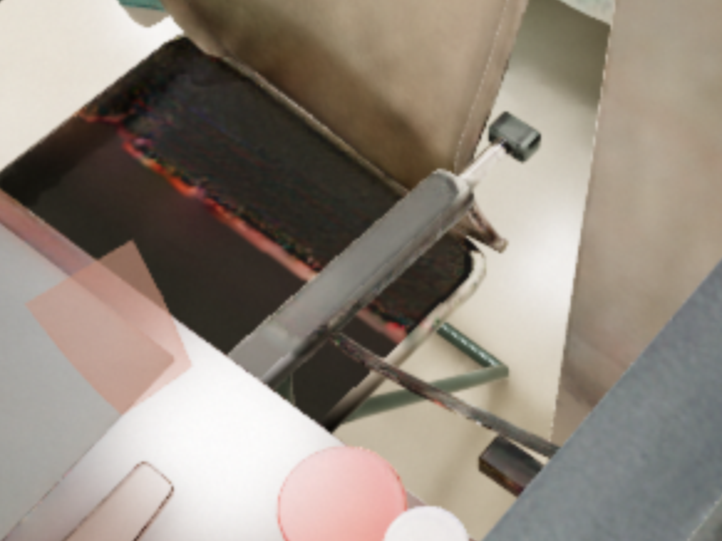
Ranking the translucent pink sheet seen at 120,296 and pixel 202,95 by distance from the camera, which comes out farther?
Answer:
Pixel 202,95
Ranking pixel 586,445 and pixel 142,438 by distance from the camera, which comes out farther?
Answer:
Pixel 142,438
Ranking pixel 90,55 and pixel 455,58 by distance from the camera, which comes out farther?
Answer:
Pixel 90,55
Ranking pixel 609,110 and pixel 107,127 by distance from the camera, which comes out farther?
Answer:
Pixel 107,127
